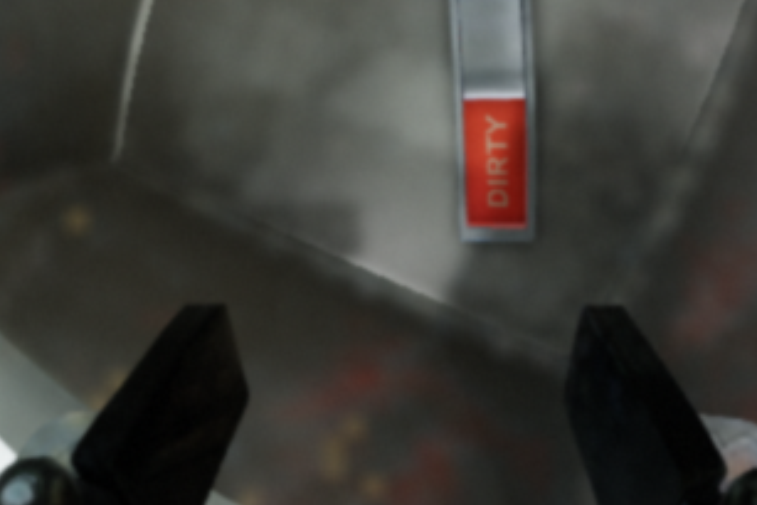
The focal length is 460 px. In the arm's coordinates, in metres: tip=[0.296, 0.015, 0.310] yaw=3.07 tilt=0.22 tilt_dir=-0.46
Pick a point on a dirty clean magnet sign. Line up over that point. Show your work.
Dirty clean magnet sign: at (504, 181)
Going straight down, the gripper lands at: (486, 167)
Gap right in the image ≈ 0.011 m
Gap up in the image ≈ -0.007 m
Image right, in the arm's axes = (cos(yaw), sin(yaw)) = (cos(3.07), sin(3.07)) = (-0.997, 0.072)
Image up, in the arm's axes = (-sin(yaw), cos(yaw)) = (-0.072, -0.997)
Move = gap right · image right + gap up · image up = 0.011 · (-0.997, 0.072) + (-0.007) · (-0.072, -0.997) = (-0.010, 0.008) m
New position = tip + move = (0.296, 0.015) + (-0.010, 0.008) = (0.286, 0.023) m
Length of the move = √((-0.010)² + 0.008²) = 0.013 m
Lined up before the move (within 0.02 m)? 0.013 < 0.02, so yes
